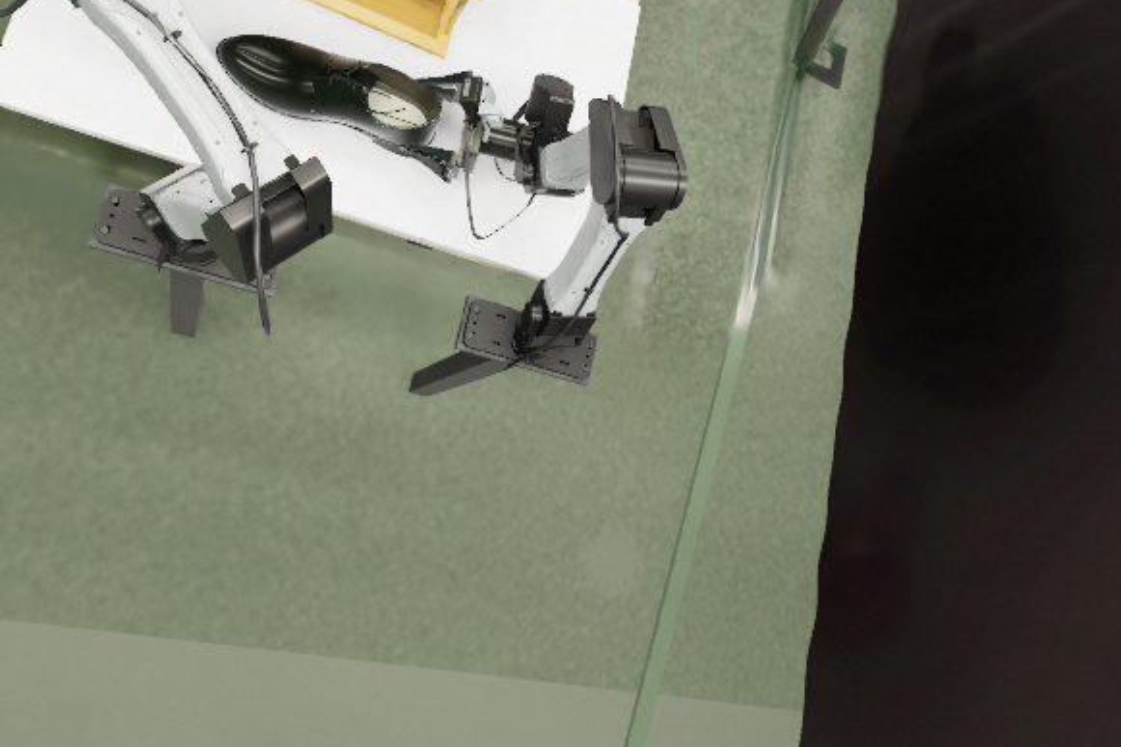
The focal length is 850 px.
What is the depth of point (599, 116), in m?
0.939
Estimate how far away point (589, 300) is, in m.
1.091
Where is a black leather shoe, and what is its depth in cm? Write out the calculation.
Pixel: (286, 80)
Edge pixels: (316, 121), (338, 54)
Size in the image = sqrt((338 - 316)**2 + (121 - 54)**2) = 71 px
Real size ~ 9.2 cm
Depth = focal length * real size / size in the image = 850 * 9.2 / 71 = 110.1 cm
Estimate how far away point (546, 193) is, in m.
1.161
